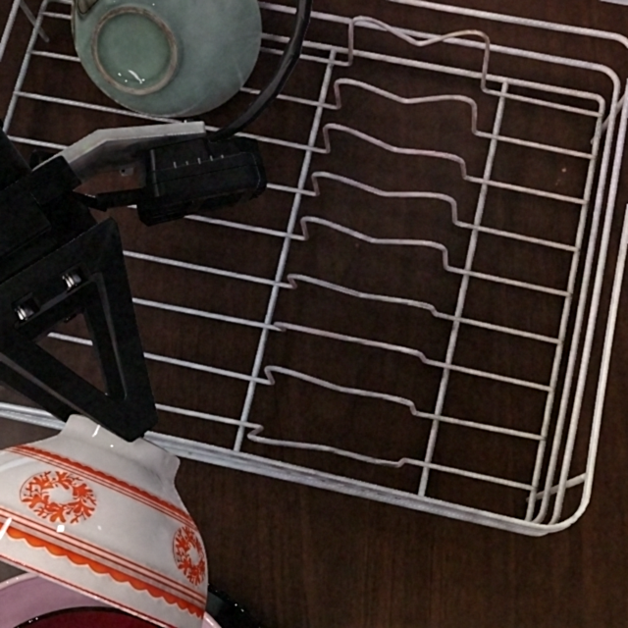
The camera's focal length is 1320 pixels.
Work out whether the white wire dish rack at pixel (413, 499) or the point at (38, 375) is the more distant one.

the white wire dish rack at pixel (413, 499)

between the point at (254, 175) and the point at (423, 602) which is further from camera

the point at (423, 602)

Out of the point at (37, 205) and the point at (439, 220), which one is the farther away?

the point at (439, 220)

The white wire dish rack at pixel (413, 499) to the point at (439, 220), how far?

22.8 centimeters

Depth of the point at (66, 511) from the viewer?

46.3 centimeters

